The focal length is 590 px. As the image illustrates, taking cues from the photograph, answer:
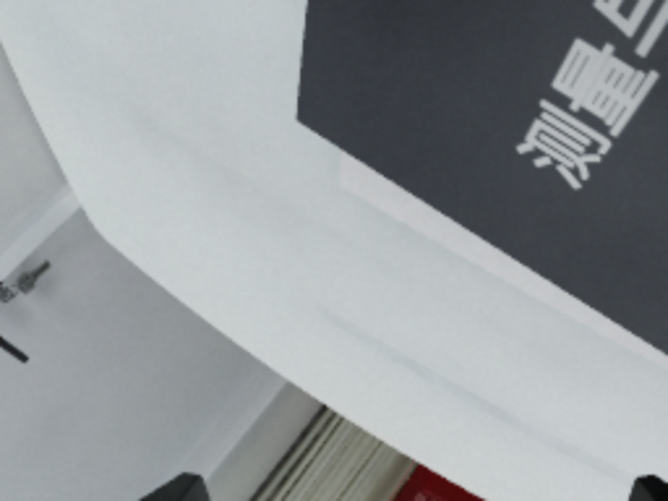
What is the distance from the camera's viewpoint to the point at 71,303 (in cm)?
98.0

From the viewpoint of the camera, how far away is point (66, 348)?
1.021m

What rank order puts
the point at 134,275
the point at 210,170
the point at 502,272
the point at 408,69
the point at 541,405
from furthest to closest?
the point at 134,275, the point at 210,170, the point at 541,405, the point at 502,272, the point at 408,69

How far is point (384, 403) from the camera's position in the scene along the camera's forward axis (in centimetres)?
49.9

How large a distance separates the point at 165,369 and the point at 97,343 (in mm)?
298

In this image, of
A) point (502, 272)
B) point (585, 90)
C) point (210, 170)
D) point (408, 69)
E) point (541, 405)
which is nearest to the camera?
point (585, 90)

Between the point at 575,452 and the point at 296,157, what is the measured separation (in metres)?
0.258

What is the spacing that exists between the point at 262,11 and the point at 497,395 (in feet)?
0.859

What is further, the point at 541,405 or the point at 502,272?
the point at 541,405

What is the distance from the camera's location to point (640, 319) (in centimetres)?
15.7

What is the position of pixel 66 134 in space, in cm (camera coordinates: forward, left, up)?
(55.7, 28.0, 11.2)

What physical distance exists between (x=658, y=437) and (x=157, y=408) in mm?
1348

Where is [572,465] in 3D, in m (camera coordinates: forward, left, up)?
(0.365, -0.160, -0.154)

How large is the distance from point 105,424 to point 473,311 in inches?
46.89

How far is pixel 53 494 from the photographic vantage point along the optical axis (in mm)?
1185

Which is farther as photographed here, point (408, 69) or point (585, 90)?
point (408, 69)

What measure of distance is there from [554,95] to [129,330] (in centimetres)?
116.9

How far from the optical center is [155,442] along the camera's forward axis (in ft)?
4.920

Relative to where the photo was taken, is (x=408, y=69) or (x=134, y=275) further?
(x=134, y=275)

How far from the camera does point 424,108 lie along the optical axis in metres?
0.151

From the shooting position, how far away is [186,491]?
10.4 centimetres

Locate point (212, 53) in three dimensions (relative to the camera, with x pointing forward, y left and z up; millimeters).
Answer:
(275, 62, 96)

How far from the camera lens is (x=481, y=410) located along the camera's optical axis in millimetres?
384
